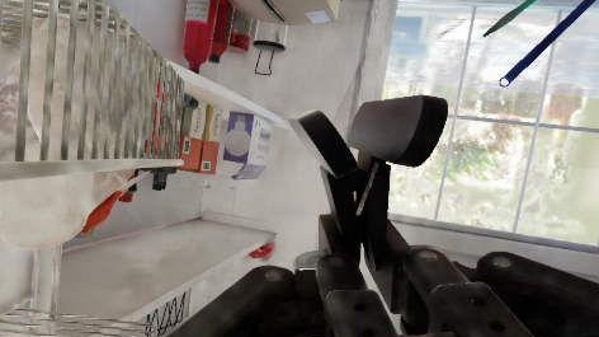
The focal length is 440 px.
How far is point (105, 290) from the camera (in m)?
0.76
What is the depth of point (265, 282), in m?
0.12
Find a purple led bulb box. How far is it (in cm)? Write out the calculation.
Pixel: (249, 151)
Opposite edges: (242, 179), (252, 114)
Span in the image = √((252 - 242)² + (179 - 114)²) = 66 px
Real span ≈ 18.0 cm
Depth = focal length × real span / span in the image = 440 × 18.0 / 66 = 120.0 cm
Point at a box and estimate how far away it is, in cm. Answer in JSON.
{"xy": [204, 164], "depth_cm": 108.0}
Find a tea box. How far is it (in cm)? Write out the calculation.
Pixel: (217, 112)
Opposite edges: (212, 140), (216, 108)
Span in the image = √((216 - 212)² + (140 - 108)²) = 32 px
Real span ≈ 8.0 cm
Depth = focal length × real span / span in the image = 440 × 8.0 / 32 = 110.0 cm
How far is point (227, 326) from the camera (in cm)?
10.0
